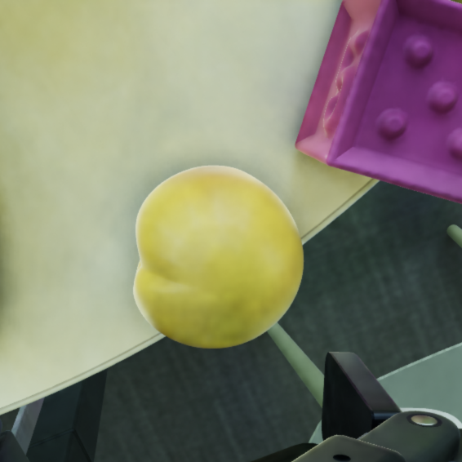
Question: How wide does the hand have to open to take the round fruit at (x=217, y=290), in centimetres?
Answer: ~5.4 cm

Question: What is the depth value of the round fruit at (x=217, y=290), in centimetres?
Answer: ~25.1 cm

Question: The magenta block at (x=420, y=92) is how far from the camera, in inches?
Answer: ~9.5 in

